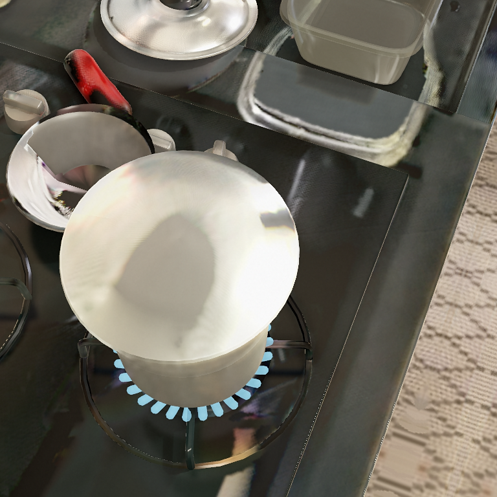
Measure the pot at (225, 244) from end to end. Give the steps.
True span ≈ 17.6 cm
Edge pixels: (128, 376), (221, 156)
Apparent span = √((221 − 128)² + (376 − 156)²) = 239 px
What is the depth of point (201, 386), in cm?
74.4
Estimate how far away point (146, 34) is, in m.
0.989
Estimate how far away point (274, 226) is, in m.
0.688
